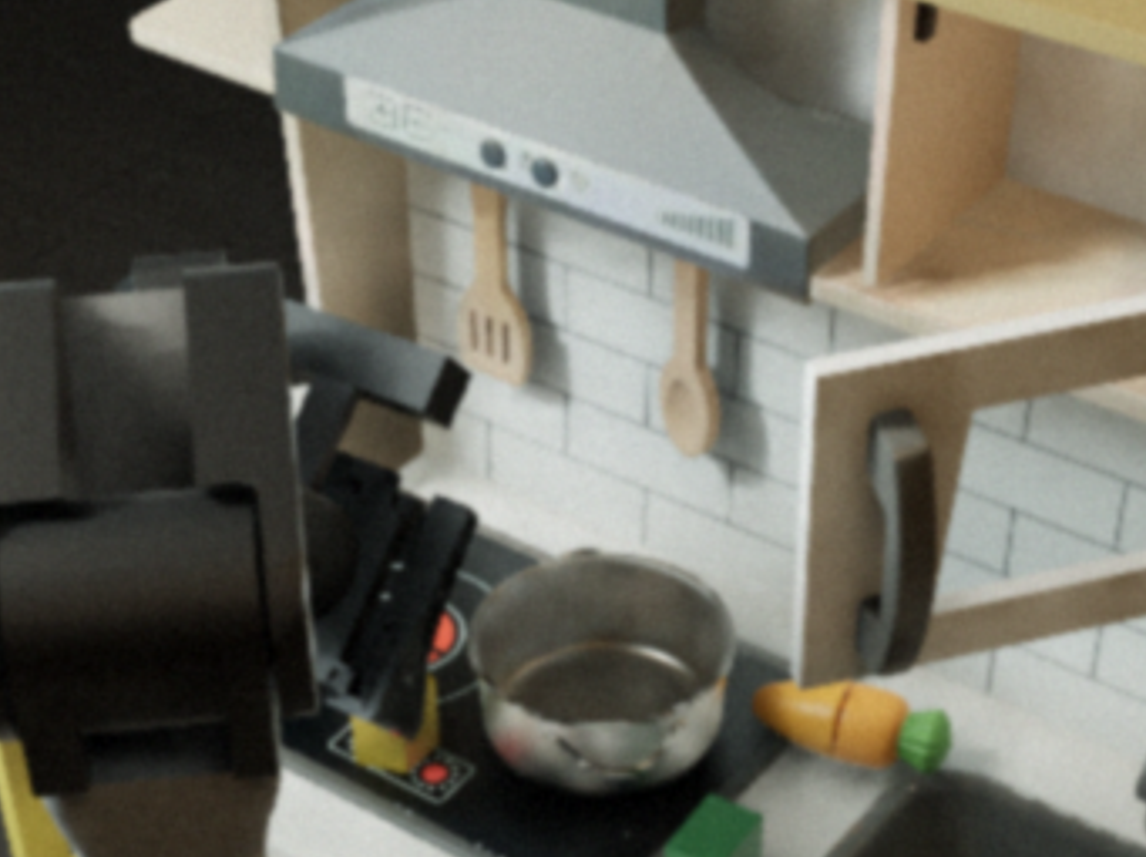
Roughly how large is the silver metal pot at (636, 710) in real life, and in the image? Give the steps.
Physical size ≈ 11.7 cm
Edge pixels: (467, 651), (722, 693)
Size in the image = √((722 - 467)² + (693 - 651)²) = 258 px
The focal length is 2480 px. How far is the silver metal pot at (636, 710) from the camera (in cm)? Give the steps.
Distance from the camera = focal length × physical size / size in the image = 2480 × 11.7 / 258 = 112.5 cm
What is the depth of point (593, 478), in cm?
126.2
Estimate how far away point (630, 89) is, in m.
0.990
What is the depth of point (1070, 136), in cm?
97.8
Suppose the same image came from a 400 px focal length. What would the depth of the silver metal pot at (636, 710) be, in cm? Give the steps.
Distance from the camera = focal length × physical size / size in the image = 400 × 11.7 / 258 = 18.1 cm
